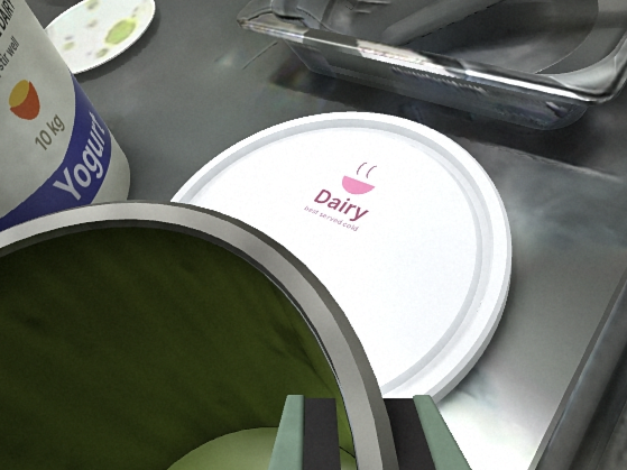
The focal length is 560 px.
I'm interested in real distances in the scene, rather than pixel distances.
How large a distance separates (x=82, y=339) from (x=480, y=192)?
0.909 ft

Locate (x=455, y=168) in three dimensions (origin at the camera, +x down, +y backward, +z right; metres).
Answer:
(-0.049, -0.420, 0.106)

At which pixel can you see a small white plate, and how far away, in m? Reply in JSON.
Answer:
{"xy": [120, 18], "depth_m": 0.711}

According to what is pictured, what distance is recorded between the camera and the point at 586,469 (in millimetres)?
509

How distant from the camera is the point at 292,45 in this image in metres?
0.519

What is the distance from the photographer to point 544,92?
0.365 metres

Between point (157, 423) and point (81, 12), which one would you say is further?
point (81, 12)

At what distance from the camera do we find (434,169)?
419 millimetres

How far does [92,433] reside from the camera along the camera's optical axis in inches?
10.35

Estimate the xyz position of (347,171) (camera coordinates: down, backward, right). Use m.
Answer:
(-0.050, -0.441, 0.026)

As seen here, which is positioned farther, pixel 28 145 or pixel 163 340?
pixel 28 145

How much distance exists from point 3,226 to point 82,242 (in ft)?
0.855

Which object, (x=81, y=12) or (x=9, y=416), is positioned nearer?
(x=9, y=416)

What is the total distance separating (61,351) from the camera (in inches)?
8.91

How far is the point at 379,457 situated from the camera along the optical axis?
0.112 m

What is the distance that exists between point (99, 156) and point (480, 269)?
1.040 ft

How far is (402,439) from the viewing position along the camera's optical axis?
0.123 m

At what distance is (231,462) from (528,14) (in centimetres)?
45.4

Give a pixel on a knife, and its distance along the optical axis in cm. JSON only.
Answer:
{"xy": [446, 7], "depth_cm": 51.7}
